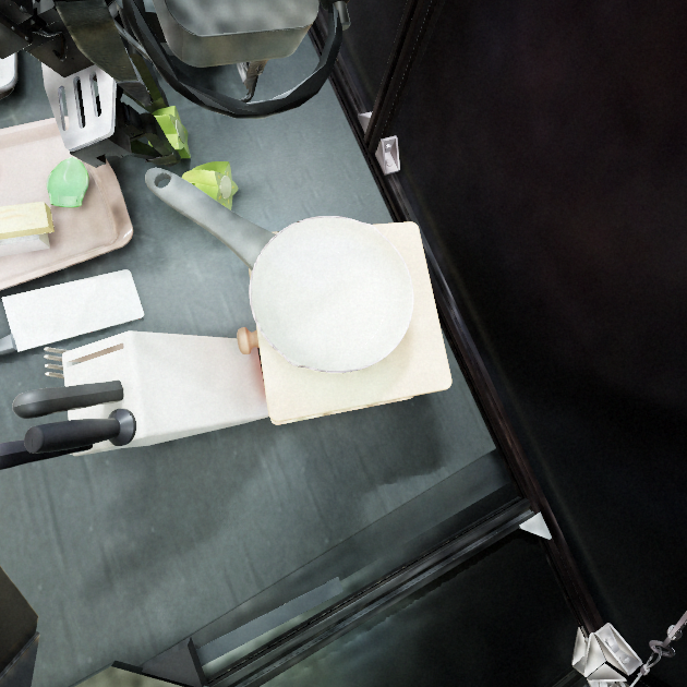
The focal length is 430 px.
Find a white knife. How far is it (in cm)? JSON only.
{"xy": [80, 303], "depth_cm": 39.4}
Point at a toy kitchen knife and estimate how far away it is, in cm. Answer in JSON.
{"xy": [72, 400], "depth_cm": 24.2}
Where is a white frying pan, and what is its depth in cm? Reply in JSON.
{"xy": [348, 321], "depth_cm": 34.0}
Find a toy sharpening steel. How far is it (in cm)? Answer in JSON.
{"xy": [123, 433], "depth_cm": 26.4}
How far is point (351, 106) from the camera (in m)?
0.50
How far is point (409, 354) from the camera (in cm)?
35.1
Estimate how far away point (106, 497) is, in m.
0.37
